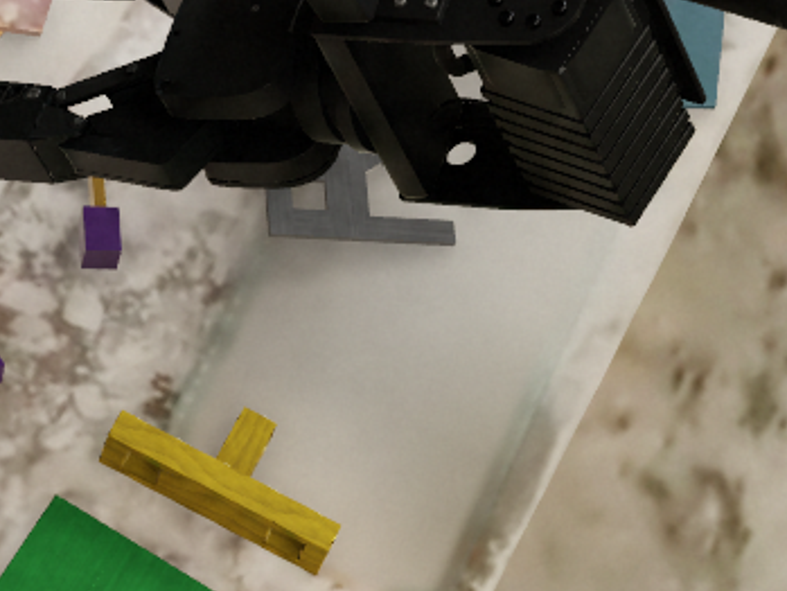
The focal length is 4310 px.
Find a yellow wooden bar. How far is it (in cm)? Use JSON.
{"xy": [147, 463], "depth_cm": 161.0}
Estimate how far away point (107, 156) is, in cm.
145.1
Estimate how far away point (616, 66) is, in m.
1.387
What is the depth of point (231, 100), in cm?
142.4
